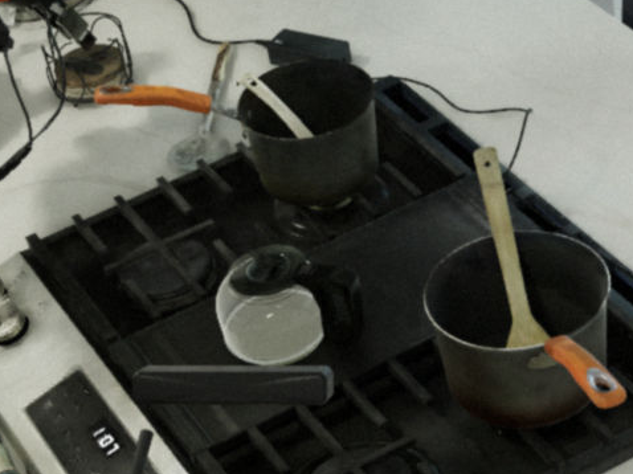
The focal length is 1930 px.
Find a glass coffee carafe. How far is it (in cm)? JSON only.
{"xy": [280, 318], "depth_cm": 212.1}
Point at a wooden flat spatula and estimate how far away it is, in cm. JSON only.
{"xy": [526, 332], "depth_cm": 204.3}
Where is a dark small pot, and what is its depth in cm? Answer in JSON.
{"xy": [335, 152], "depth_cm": 231.9}
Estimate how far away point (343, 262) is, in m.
2.295
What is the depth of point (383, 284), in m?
2.254
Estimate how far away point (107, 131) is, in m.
2.636
